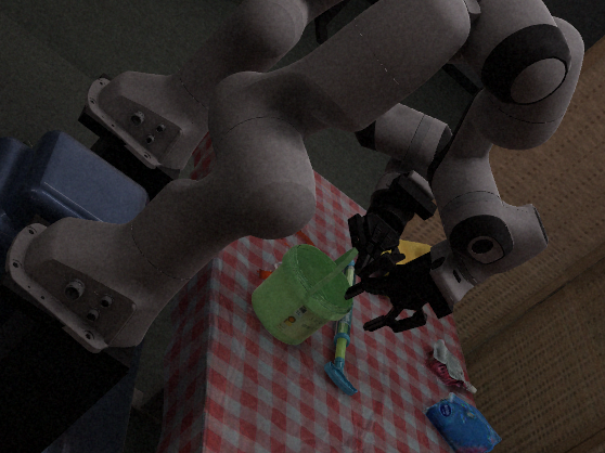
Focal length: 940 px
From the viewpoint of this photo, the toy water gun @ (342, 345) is 5.6 feet away.
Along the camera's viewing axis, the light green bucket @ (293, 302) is 5.2 feet out.
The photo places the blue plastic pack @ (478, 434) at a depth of 5.9 feet.
